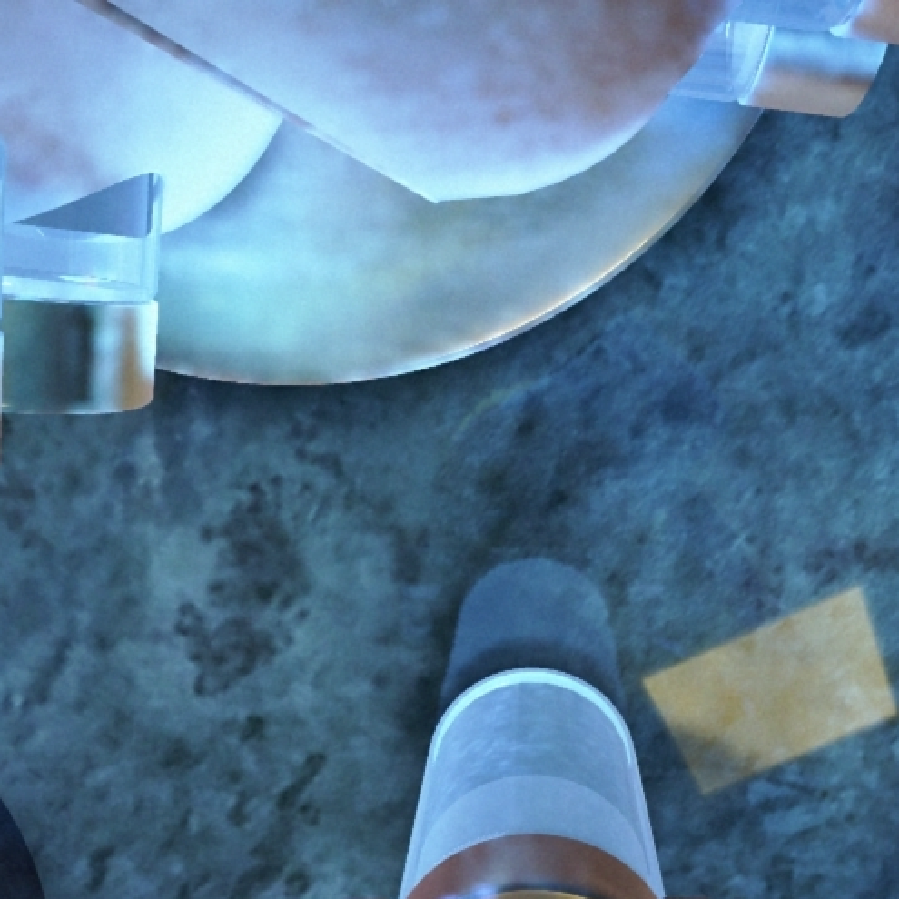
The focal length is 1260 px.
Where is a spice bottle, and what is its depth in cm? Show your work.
Position in the image: (551, 743)
Edge pixels: (419, 795), (640, 786)
Size in pixels = sqrt((640 - 419)^2 + (795 - 786)^2) = 221 px
Physical size ≈ 3.9 cm
Depth = focal length * physical size / size in pixels = 1260 * 3.9 / 221 = 22.2 cm
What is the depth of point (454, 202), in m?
0.22
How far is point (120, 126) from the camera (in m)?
0.15
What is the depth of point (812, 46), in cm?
16.0
